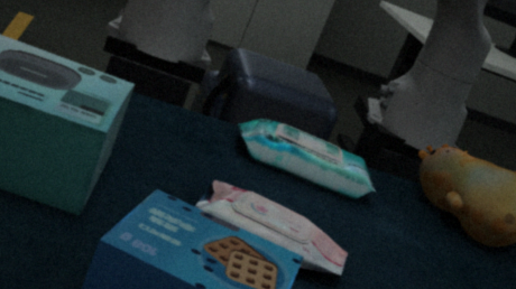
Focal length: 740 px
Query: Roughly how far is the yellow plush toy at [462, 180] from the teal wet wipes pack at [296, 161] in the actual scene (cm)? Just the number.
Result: 25.6
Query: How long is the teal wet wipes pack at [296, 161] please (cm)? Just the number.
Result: 20.1
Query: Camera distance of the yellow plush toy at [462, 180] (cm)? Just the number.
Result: 109.4
